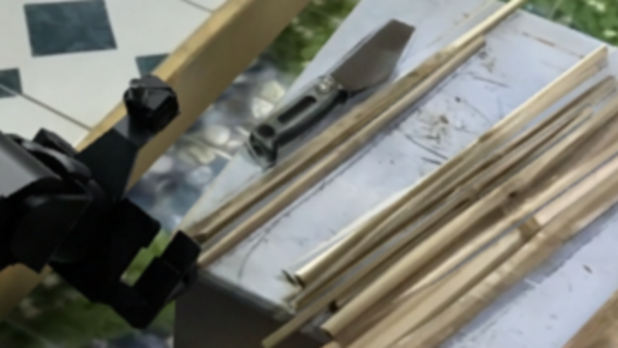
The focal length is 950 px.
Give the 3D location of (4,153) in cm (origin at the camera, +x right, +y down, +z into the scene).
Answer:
(-16.6, -1.1, 51.4)

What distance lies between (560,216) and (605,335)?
132 mm

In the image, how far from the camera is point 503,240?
85.6cm

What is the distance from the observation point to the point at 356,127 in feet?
3.074

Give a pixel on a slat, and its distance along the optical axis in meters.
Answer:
(399, 247), 0.830 meters

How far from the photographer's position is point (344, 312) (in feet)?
2.555

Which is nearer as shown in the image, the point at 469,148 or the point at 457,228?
the point at 457,228

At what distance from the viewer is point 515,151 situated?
0.950 m

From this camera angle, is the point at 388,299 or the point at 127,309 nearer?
the point at 127,309

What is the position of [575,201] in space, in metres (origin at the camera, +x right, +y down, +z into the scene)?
(0.255, 0.026, 0.912)

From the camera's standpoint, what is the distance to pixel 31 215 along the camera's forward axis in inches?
19.82

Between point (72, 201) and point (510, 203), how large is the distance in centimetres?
49.1

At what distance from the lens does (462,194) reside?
0.887 meters

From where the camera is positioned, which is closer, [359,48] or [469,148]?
[469,148]

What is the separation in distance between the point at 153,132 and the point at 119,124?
2.4cm

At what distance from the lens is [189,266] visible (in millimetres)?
608

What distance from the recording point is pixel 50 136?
25.44 inches

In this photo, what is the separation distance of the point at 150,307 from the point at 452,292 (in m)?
0.309

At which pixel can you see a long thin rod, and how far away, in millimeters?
[397,86], 991 millimeters
